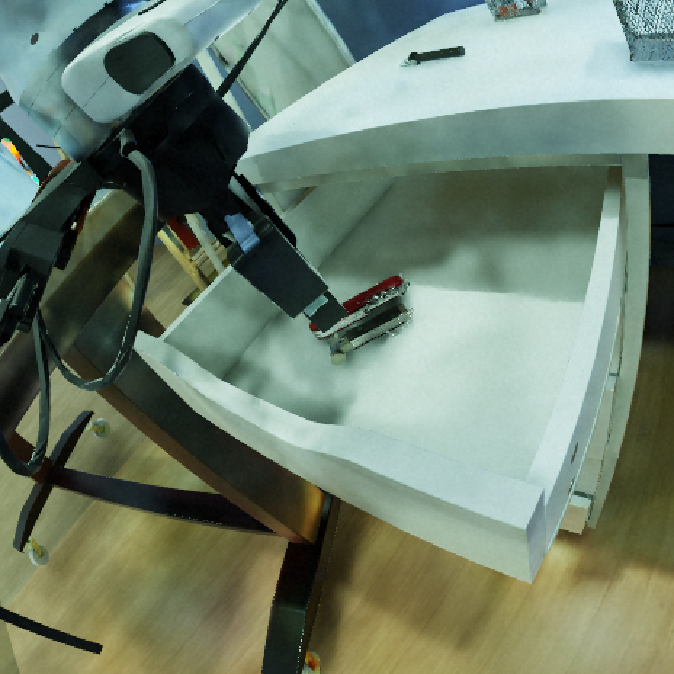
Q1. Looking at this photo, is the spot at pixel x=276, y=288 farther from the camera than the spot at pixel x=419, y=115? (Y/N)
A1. N

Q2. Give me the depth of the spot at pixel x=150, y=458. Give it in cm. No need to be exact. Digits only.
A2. 127

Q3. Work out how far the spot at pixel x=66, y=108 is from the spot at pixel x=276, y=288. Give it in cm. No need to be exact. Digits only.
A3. 13

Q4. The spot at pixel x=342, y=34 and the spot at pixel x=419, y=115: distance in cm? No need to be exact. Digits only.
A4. 95

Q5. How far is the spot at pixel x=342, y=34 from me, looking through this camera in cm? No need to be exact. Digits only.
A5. 91

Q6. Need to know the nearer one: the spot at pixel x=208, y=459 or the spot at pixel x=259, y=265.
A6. spot at pixel x=259, y=265

